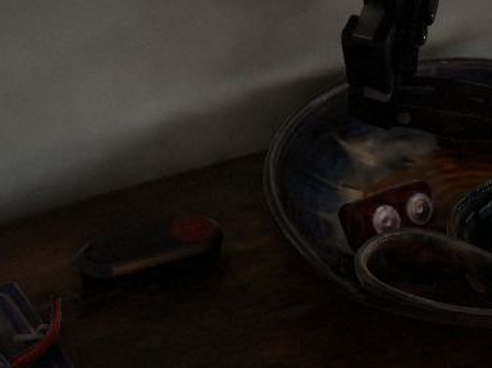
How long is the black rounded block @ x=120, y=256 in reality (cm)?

9.6 cm

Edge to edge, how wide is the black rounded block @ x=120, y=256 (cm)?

3.7 cm

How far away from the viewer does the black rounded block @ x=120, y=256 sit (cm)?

95.6 cm

